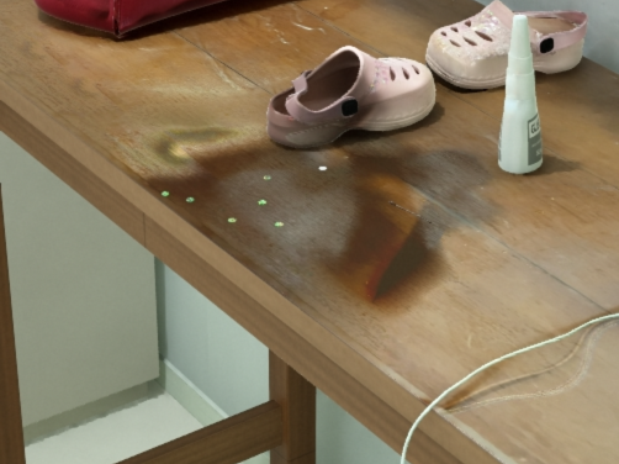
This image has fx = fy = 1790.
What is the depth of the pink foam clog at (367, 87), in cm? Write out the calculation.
Real span ~ 14.8 cm
Edge pixels: (267, 110), (431, 74)
Apparent span = sqrt((431 - 267)**2 + (110 - 74)**2) = 168 px
Depth = focal length * real span / apparent span = 1790 * 14.8 / 168 = 157.7 cm
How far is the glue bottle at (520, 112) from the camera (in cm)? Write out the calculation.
Real span ~ 9.8 cm
Edge pixels: (520, 58), (520, 174)
Apparent span = 174 - 58 = 116 px
Depth = focal length * real span / apparent span = 1790 * 9.8 / 116 = 151.2 cm
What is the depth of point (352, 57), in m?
1.518
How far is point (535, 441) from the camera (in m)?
1.136
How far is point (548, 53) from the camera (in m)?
1.611
